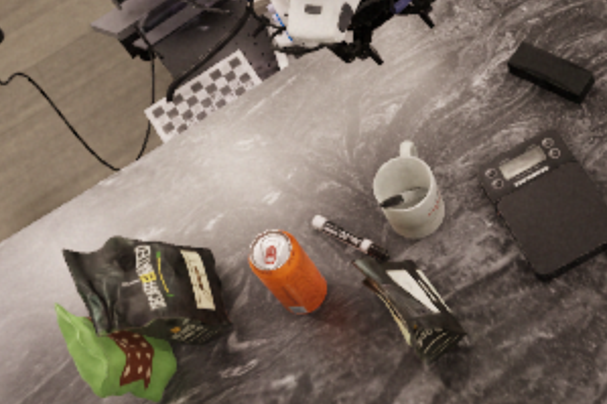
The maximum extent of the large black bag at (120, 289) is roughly 0.2m.
